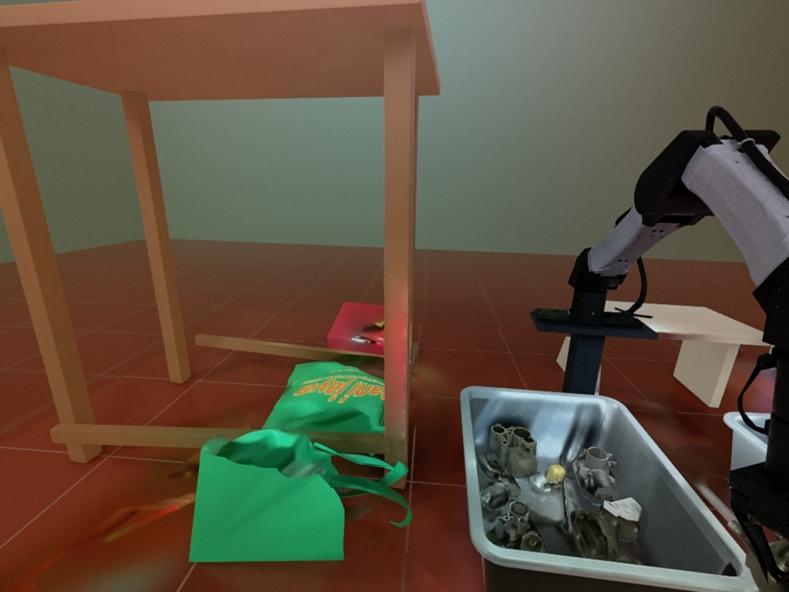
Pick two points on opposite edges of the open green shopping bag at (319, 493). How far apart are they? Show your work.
Physical span ≈ 26.7 cm
Edge pixels: (196, 495), (398, 493)
Apparent span = √((398 - 196)² + (495 - 493)²) = 202 px
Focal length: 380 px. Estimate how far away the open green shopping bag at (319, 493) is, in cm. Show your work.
Depth = focal length × physical span / apparent span = 380 × 26.7 / 202 = 50.2 cm
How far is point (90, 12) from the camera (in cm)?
46.9
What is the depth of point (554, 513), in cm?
63.4
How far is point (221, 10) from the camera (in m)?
0.444
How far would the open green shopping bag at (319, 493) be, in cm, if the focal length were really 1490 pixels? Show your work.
Depth = focal length × physical span / apparent span = 1490 × 26.7 / 202 = 196.9 cm
